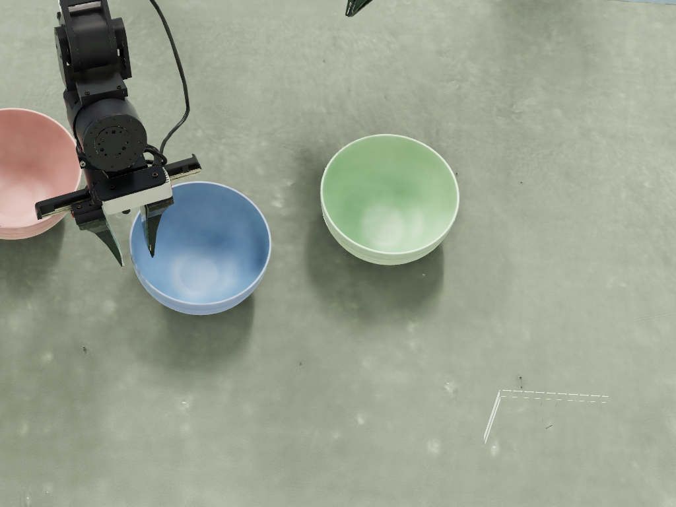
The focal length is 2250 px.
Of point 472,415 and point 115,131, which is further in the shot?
point 472,415

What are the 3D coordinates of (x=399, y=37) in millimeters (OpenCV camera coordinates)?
(70, -245, 2551)

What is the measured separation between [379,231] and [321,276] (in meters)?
0.083

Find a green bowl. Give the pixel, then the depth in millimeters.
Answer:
(391, 197), 2439 millimeters

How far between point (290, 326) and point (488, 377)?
214mm

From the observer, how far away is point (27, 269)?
2369 millimetres

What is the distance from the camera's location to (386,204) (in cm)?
243.7

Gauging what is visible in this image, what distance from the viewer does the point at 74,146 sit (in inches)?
93.04

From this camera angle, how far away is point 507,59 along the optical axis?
2549 mm

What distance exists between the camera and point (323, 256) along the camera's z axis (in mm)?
2406

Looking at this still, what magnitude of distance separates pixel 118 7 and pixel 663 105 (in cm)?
62.3

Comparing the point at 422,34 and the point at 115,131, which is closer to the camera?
the point at 115,131

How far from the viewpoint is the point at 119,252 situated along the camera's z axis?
228.4cm

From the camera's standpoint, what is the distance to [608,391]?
92.75 inches

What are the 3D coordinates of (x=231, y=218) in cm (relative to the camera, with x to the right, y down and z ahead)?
(-11.3, -3.7, 238.1)

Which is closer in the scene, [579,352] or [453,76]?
[579,352]

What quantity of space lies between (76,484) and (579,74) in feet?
2.449

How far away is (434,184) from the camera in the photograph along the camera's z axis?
7.931 feet
